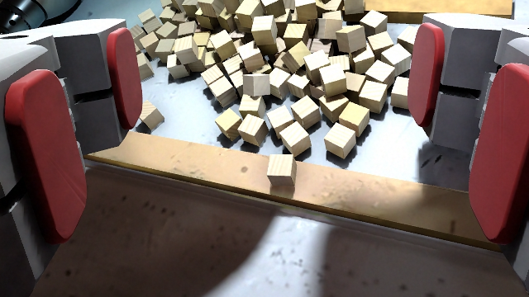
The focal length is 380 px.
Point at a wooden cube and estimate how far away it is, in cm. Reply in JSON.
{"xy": [334, 76], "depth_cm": 16.8}
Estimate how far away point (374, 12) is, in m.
0.195
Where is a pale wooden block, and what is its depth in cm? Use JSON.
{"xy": [286, 162], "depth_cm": 15.3}
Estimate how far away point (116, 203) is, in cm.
18.7
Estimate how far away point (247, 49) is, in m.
0.190
